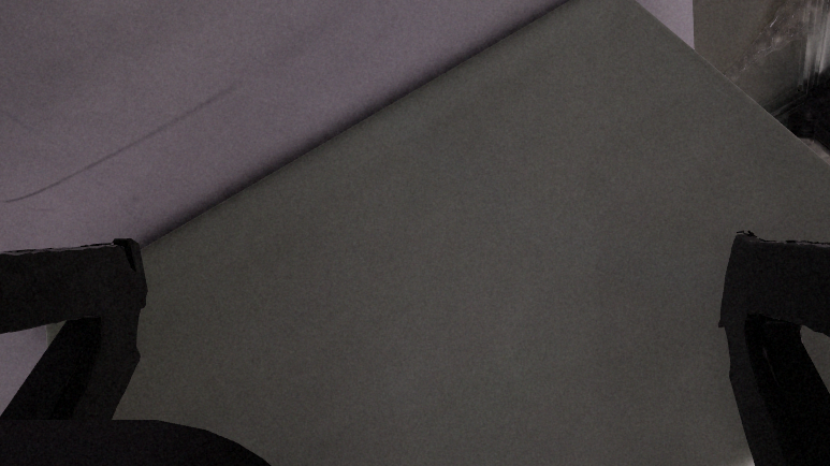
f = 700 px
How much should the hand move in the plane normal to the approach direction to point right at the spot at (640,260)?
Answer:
Aligning the claw with the spot at (640,260) in the gripper frame takes 46 mm right and 27 mm down.
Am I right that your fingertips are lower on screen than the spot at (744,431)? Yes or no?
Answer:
No.
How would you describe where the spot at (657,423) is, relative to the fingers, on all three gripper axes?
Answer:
I can touch the spot at (657,423) with my fingertips by moving 45 mm right, 49 mm down and 24 mm forward.
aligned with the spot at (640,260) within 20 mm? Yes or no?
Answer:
no
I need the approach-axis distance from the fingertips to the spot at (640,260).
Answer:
Along the gripper's pointing direction, the spot at (640,260) lies ahead of the fingertips by 60 mm.
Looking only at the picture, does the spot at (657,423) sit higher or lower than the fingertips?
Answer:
The spot at (657,423) is lower in the picture.
